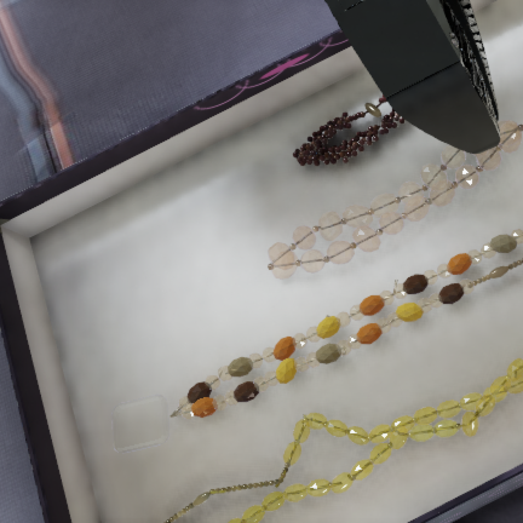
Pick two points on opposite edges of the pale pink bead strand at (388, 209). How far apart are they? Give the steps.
Actual span ≈ 10.6 cm
Opposite edges: (272, 273), (521, 138)
Apparent span = √((521 - 272)² + (273 - 138)²) = 283 px
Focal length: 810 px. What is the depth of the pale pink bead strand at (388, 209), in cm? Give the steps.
Depth = focal length × actual span / apparent span = 810 × 10.6 / 283 = 30.3 cm
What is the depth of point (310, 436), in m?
0.287
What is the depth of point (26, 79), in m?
0.400
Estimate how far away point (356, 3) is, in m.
0.237
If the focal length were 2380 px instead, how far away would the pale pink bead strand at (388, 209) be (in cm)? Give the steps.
Depth = focal length × actual span / apparent span = 2380 × 10.6 / 283 = 89.1 cm
